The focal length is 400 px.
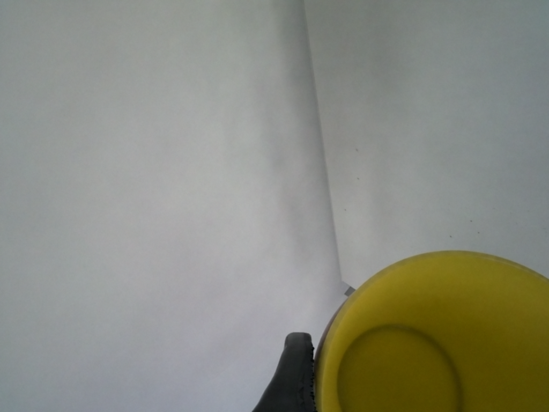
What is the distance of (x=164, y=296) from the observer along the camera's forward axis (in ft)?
1.304

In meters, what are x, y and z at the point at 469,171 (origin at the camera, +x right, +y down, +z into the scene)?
(0.170, -0.030, 0.349)

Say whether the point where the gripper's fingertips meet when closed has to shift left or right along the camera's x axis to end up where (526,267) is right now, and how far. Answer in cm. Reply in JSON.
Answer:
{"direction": "right", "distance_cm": 1.7}

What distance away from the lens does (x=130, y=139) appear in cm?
28.5

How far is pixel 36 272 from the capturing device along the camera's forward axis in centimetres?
28.0

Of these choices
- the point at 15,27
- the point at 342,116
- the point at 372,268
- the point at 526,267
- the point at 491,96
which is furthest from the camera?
the point at 372,268

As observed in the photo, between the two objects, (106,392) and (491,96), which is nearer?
(491,96)

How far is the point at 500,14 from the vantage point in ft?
0.799

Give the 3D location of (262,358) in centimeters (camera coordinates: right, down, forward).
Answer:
(-2.0, 25.2, 66.3)

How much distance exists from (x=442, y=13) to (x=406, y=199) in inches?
8.48

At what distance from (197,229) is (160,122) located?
0.124m

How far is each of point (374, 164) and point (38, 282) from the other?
1.090 feet

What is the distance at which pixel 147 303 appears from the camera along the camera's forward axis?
0.383 m

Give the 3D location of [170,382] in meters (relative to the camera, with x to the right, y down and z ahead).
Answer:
(-0.125, 0.212, 0.483)

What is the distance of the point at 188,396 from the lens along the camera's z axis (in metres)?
0.534

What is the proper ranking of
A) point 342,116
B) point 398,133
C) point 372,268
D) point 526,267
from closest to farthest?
point 526,267 → point 398,133 → point 342,116 → point 372,268

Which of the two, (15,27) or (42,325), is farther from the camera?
(42,325)

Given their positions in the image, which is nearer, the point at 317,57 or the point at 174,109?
the point at 174,109

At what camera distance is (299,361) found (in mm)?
87

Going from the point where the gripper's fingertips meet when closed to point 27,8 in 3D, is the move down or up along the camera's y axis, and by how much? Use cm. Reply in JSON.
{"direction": "up", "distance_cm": 13.9}

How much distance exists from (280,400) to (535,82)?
0.900ft

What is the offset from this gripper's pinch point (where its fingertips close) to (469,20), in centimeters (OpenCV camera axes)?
(7.8, -15.8, 15.2)

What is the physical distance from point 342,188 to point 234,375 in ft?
1.081

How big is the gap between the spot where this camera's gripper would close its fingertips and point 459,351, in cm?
6.2

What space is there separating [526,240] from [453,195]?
7.3 centimetres

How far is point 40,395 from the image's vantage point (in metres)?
0.336

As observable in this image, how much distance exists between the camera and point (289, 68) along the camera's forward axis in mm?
376
